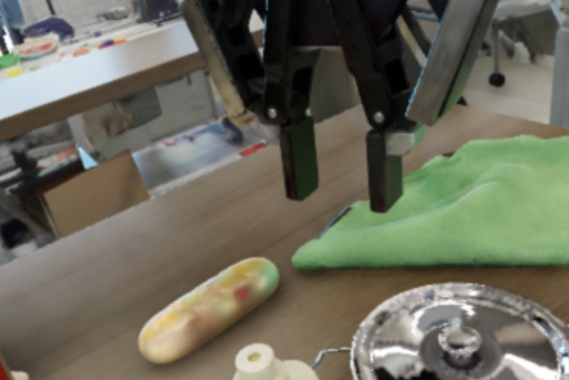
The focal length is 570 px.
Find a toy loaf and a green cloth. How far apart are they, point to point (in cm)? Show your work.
Toy loaf: at (159, 345), depth ≈ 32.7 cm
Green cloth: at (528, 213), depth ≈ 37.7 cm
Gap across the image ≈ 24.4 cm
Depth gap = 37.7 - 32.7 = 5.0 cm
Total distance = sqrt(gap across the image^2 + depth gap^2) = sqrt(24.4^2 + 5.0^2) = 24.9 cm
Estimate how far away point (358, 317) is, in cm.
33.9
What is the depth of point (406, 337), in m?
0.275
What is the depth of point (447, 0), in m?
0.203
